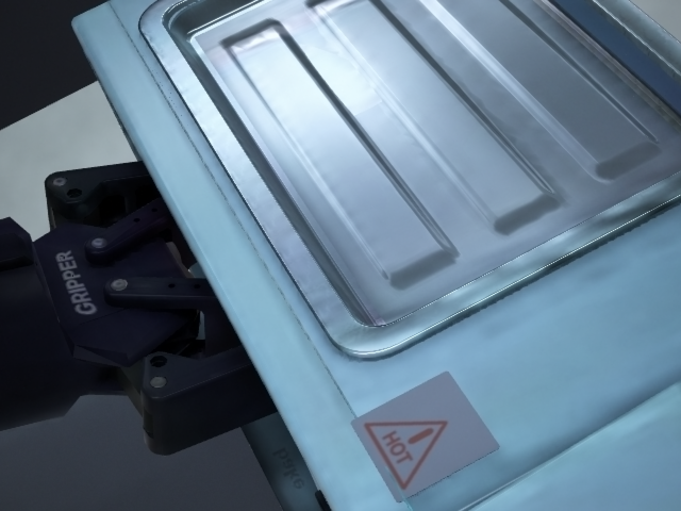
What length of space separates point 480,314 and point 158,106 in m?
0.175

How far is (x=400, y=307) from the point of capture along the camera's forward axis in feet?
1.496

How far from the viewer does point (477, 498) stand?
15.27 inches

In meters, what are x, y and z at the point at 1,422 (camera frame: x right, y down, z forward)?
(-0.115, 0.057, 0.497)

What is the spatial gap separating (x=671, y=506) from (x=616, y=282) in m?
0.084

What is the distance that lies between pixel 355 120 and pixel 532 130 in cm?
6.7

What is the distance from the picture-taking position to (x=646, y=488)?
1.210ft

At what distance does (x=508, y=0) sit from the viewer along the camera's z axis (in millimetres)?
552

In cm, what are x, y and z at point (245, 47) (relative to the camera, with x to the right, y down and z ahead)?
(-3.7, -8.2, 57.4)

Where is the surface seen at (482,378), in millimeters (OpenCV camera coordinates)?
(40, 35, 416)

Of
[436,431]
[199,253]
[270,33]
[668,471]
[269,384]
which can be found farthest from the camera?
[270,33]

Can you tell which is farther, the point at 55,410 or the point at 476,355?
the point at 55,410

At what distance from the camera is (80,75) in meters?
2.394

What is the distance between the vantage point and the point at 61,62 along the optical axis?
7.991 feet

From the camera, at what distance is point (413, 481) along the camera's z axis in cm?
39.6

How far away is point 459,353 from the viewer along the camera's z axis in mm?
424

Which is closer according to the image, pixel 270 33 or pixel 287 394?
pixel 287 394

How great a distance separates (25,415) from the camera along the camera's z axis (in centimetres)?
49.9

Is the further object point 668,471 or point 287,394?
point 287,394

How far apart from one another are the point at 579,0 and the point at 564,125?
5.8 cm

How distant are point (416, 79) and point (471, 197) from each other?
70 millimetres

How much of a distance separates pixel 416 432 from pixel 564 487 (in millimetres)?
49

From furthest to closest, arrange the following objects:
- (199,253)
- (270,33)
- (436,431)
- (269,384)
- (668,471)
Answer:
(270,33), (199,253), (269,384), (436,431), (668,471)
